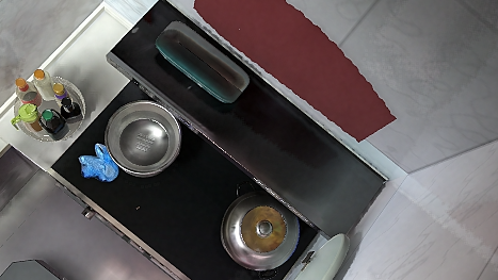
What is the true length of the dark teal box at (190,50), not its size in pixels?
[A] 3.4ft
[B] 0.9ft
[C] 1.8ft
[B]

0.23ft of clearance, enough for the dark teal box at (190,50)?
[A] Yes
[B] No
[B]

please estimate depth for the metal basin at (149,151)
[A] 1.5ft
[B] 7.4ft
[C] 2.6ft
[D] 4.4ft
[B]

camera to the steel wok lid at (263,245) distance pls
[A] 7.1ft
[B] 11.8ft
[A]

